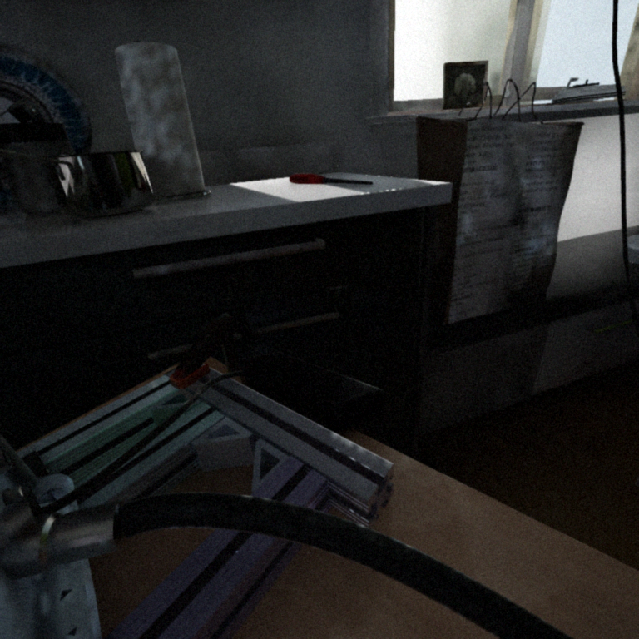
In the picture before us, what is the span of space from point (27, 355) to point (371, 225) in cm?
66.8

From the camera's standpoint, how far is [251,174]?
3.668 feet

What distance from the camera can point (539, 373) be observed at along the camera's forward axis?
1340mm

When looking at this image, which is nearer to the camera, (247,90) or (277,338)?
(277,338)

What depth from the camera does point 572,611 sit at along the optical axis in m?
0.192

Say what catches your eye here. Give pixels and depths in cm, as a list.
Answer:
- paper bag [510,230]: 95.9 cm
- white paper towel roll [156,116]: 68.7 cm
- steel pot [92,195]: 56.7 cm
- red handle [294,178]: 89.8 cm

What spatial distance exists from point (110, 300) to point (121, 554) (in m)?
0.451

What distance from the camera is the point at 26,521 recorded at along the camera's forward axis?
0.552 ft

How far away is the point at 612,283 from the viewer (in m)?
1.238

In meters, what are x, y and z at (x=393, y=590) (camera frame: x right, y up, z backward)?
(0.047, -0.170, -0.209)

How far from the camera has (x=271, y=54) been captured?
3.358 feet

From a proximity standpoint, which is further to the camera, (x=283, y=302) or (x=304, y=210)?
(x=283, y=302)

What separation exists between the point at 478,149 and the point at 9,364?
41.64 inches

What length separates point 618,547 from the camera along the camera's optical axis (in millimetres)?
878

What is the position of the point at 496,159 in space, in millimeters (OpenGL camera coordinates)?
(439, 398, -825)

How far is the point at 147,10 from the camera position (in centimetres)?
89.6

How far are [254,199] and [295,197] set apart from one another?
0.092 metres

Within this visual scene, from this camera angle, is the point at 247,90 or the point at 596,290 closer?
the point at 247,90
